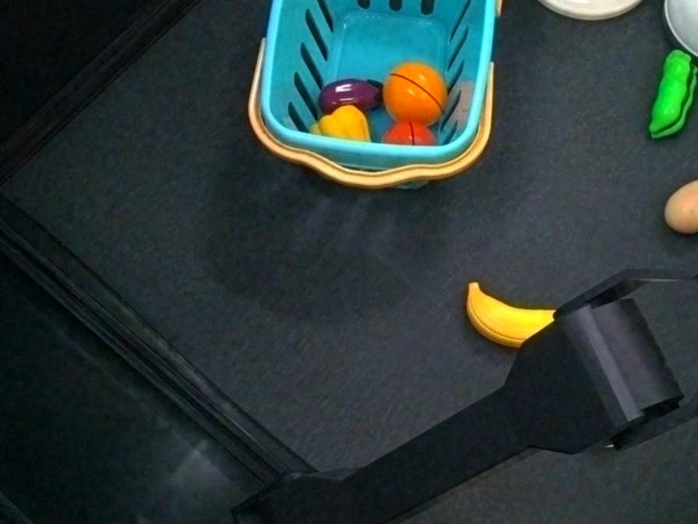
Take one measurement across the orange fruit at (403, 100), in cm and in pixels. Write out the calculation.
Real size ≈ 5.6 cm
Edge pixels: (383, 85), (433, 123)
Size in the image = √((433 − 383)² + (123 − 85)²) = 63 px
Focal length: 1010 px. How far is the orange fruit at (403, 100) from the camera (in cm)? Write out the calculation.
Depth = focal length × real size ÷ size in the image = 1010 × 5.6 ÷ 63 = 89.8 cm
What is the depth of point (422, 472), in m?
0.621
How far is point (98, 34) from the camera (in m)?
0.935
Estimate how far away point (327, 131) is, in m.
0.874
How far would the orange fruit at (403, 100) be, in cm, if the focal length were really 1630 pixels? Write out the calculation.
Depth = focal length × real size ÷ size in the image = 1630 × 5.6 ÷ 63 = 144.9 cm
